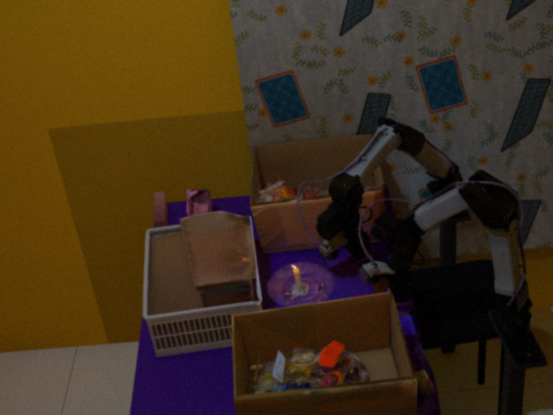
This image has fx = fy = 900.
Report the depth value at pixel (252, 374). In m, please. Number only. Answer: 2.21
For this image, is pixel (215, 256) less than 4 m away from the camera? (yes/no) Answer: Yes.
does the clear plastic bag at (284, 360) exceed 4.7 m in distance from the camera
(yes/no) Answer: No.
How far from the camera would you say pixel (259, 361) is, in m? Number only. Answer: 2.28
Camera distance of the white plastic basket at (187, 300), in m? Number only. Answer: 2.35
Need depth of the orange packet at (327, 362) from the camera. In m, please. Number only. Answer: 2.17
